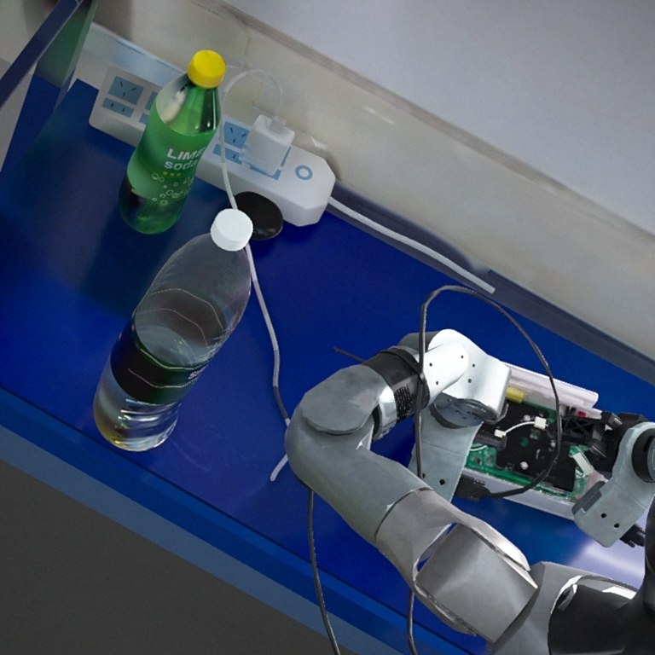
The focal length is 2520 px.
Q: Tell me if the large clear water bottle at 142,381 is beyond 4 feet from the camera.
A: Yes.
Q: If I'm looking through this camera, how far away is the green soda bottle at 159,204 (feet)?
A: 7.8 feet.
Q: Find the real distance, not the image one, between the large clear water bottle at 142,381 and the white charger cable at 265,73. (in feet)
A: 1.2 feet.
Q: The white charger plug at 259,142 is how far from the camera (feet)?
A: 8.0 feet.
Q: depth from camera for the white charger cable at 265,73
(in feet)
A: 7.8 feet.
